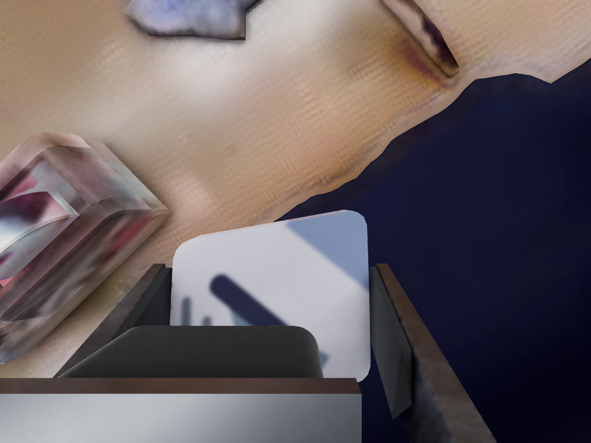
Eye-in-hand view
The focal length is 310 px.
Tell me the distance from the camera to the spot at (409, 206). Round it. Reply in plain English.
Close to 0.20 meters.
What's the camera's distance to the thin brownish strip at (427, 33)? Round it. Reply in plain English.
It's roughly 0.19 meters from the lens.
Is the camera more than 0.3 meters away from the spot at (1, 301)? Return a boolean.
false
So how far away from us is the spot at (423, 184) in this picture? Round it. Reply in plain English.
Approximately 0.20 meters.
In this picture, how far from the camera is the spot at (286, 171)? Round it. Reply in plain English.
Looks like 0.20 meters.
